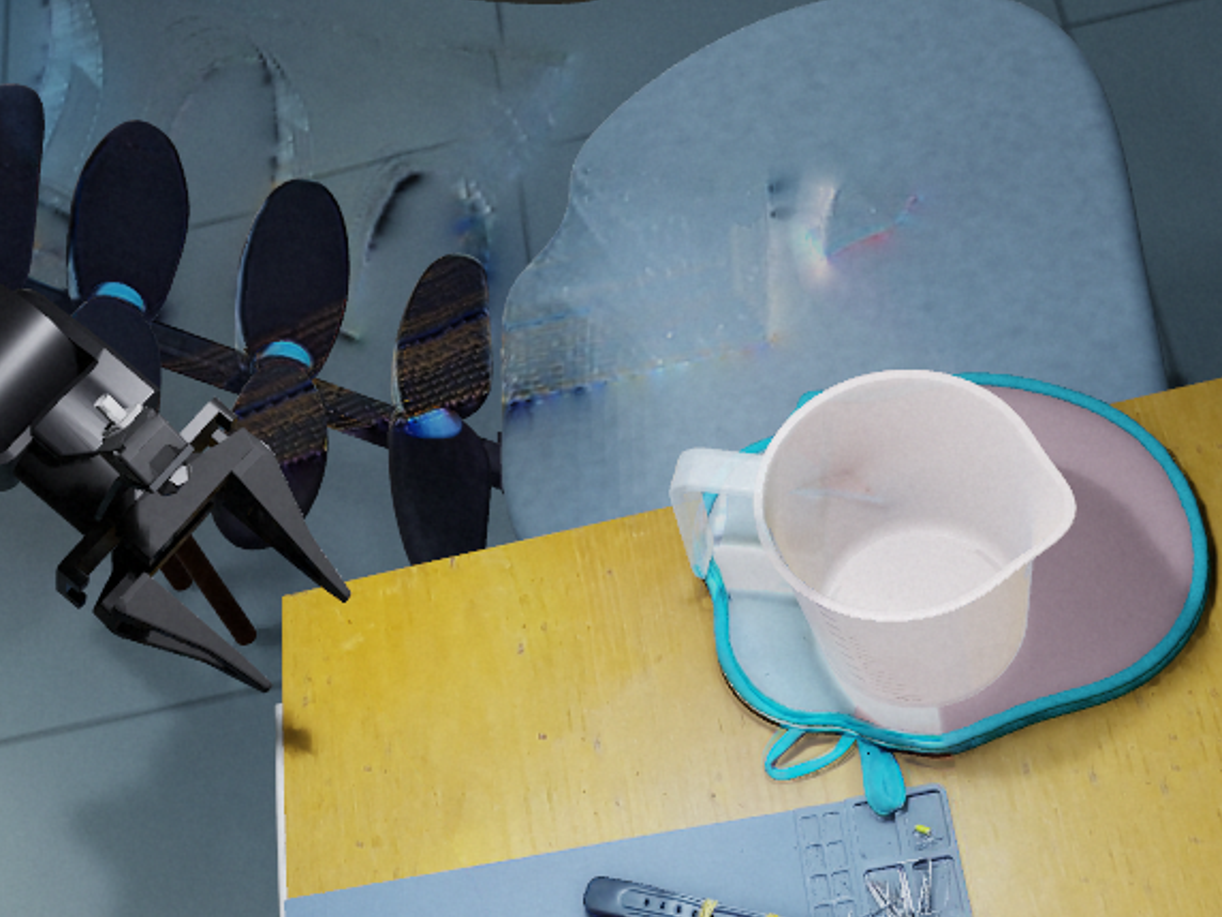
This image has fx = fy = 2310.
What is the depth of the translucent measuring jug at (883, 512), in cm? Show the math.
Physical size ≈ 14.0 cm
Endpoints: (775, 434), (1027, 616)
Size in pixels = √((1027 - 775)² + (616 - 434)²) = 311 px
Depth = focal length · physical size / size in pixels = 2310 · 14.0 / 311 = 104.0 cm
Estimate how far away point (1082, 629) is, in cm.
108.5
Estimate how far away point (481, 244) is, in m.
2.44
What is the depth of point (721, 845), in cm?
107.2
